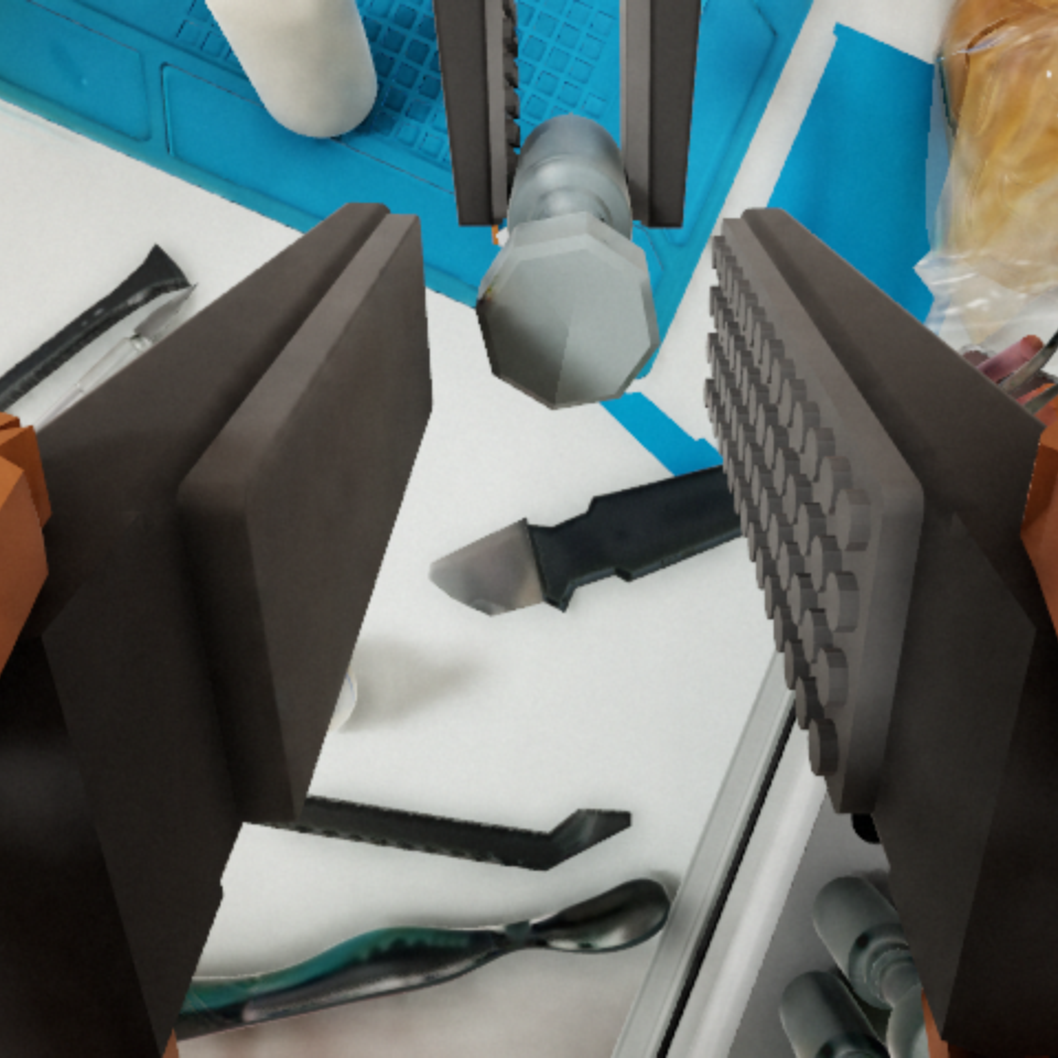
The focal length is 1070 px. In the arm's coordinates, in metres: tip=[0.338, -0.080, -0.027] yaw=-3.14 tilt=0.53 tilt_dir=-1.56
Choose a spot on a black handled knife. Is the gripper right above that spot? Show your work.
Black handled knife: pixel (596, 541)
Going straight down, the gripper lands at: (568, 328)
Offset right in the image ≈ 0.006 m
Offset up in the image ≈ -0.015 m
Image right, in the arm's axes = (cos(yaw), sin(yaw)) = (cos(-3.14), sin(-3.14)) = (-1.000, -0.002)
Image up, in the arm's axes = (-sin(yaw), cos(yaw)) = (0.002, -1.000)
Move = offset right × image right + offset up × image up = 0.006 × (-1.000, -0.002) + (-0.015) × (0.002, -1.000) = (-0.006, 0.015) m
Goal = tip + move = (0.338, -0.080) + (-0.006, 0.015) = (0.332, -0.065) m
Length of the move = √((-0.006)² + 0.015²) = 0.016 m
Lined up (within 0.02 m)? 0.016 < 0.02, so yes
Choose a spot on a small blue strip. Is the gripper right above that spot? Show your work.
Small blue strip: pixel (657, 441)
Going straight down, the gripper lands at: (568, 328)
Offset right in the image ≈ 0.024 m
Offset up in the image ≈ 0.015 m (as if seen from straight overhead; perspective puts the point's pixel below the landing spot)
Image right, in the arm's axes = (cos(yaw), sin(yaw)) = (cos(-3.14), sin(-3.14)) = (-1.000, -0.002)
Image up, in the arm's axes = (-sin(yaw), cos(yaw)) = (0.002, -1.000)
Move = offset right × image right + offset up × image up = 0.024 × (-1.000, -0.002) + 0.015 × (0.002, -1.000) = (-0.024, -0.015) m
Goal = tip + move = (0.338, -0.080) + (-0.024, -0.015) = (0.314, -0.095) m
Length of the move = √((-0.024)² + (-0.015)²) = 0.028 m
Lined up (within 0.02 m)? 0.028 ≥ 0.02, so no
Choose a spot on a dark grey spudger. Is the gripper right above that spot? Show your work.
Dark grey spudger: pixel (31, 366)
Going straight down, the gripper lands at: (568, 328)
Offset right in the image ≈ -0.155 m
Offset up in the image ≈ 0.034 m (as if seen from straight overhead; perspective puts the point's pixel below the landing spot)
Image right, in the arm's axes = (cos(yaw), sin(yaw)) = (cos(-3.14), sin(-3.14)) = (-1.000, -0.002)
Image up, in the arm's axes = (-sin(yaw), cos(yaw)) = (0.002, -1.000)
Move = offset right × image right + offset up × image up = -0.155 × (-1.000, -0.002) + 0.034 × (0.002, -1.000) = (0.155, -0.034) m
Goal = tip + move = (0.338, -0.080) + (0.155, -0.034) = (0.493, -0.114) m
Length of the move = √(0.155² + (-0.034)²) = 0.159 m
Lined up (within 0.02 m)? 0.159 ≥ 0.02, so no
